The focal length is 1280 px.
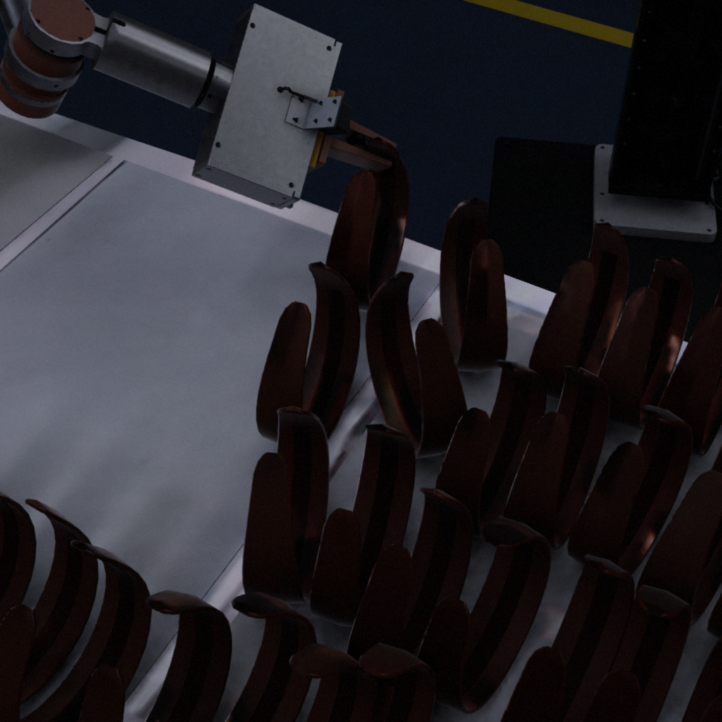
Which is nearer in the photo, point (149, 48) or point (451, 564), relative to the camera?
point (451, 564)

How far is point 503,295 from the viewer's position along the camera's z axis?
1019mm

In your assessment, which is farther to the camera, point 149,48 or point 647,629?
point 149,48

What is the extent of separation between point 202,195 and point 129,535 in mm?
420

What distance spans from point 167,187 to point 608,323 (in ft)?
1.542

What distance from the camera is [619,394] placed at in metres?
1.000

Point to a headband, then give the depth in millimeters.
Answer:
[428, 381], 951 millimeters

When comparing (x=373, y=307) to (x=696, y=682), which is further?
(x=373, y=307)

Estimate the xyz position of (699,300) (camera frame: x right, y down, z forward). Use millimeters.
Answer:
(451, -80, 1704)

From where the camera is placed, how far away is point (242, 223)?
4.116 feet

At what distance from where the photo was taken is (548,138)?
2.589 meters

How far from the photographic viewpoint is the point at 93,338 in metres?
1.142

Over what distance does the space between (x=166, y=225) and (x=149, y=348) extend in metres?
0.170

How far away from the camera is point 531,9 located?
9.619 ft

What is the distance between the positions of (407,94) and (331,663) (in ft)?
6.801

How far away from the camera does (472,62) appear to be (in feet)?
9.121

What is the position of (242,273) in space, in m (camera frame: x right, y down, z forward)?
(-0.111, -0.082, 1.204)

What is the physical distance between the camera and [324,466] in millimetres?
975
